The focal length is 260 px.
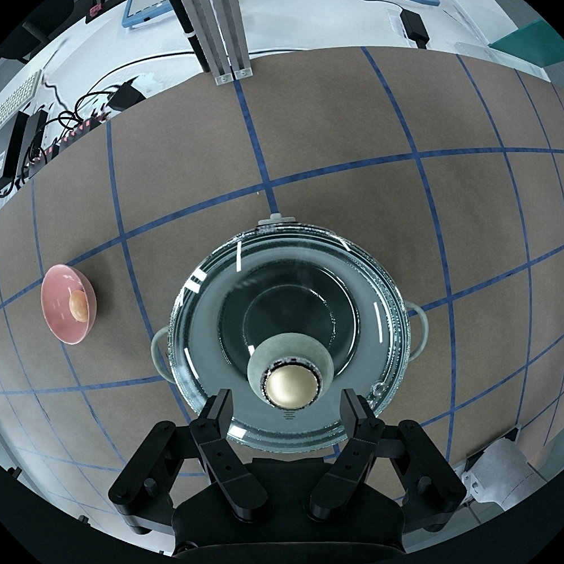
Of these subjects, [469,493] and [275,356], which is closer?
[275,356]

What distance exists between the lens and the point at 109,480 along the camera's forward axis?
16.74 inches

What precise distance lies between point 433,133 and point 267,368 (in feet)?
1.437

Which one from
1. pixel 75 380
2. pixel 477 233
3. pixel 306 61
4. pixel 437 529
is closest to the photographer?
pixel 437 529

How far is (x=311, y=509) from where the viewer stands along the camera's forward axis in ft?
0.202

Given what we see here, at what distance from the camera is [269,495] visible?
7.1 centimetres

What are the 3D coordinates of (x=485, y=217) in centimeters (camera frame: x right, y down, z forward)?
(36.2, -11.5, 34.3)

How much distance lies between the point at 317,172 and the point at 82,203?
1.339 ft

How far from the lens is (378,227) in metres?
0.349

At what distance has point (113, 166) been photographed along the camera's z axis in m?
0.339

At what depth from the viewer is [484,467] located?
35.1 cm

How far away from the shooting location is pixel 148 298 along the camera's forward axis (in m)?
0.364

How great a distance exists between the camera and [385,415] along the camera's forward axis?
0.386 metres

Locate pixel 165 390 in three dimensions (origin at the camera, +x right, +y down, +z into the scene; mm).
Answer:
(-201, 188, 383)

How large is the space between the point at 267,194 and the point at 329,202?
0.288ft

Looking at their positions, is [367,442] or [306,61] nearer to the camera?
[367,442]

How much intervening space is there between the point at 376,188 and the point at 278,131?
0.167m

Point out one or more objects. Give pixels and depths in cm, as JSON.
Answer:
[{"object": "black power bricks", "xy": [412, 27], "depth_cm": 33.3}, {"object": "pink bowl", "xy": [51, 298], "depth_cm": 32.8}]
